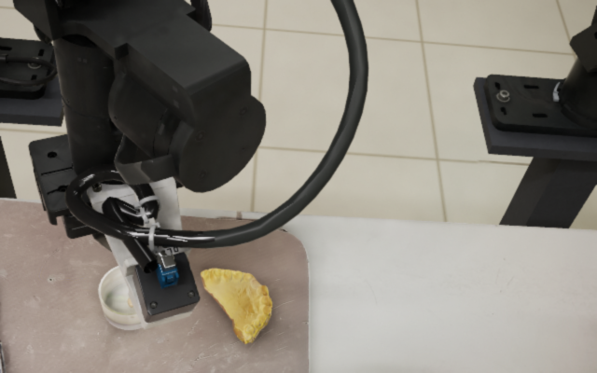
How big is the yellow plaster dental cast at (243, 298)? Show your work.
Physical size ≈ 5.4 cm
Edges: (223, 269), (263, 327)
Size in the image = √((263 - 223)² + (327 - 269)²) = 70 px
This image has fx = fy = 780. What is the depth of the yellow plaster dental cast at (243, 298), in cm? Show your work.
Distance = focal length × physical size / size in the image = 780 × 5.4 / 70 = 60.2 cm
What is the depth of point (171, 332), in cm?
58.5
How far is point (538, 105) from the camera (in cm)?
76.1
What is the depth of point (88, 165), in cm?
46.0
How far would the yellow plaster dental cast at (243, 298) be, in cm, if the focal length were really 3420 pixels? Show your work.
Distance = focal length × physical size / size in the image = 3420 × 5.4 / 70 = 263.8 cm
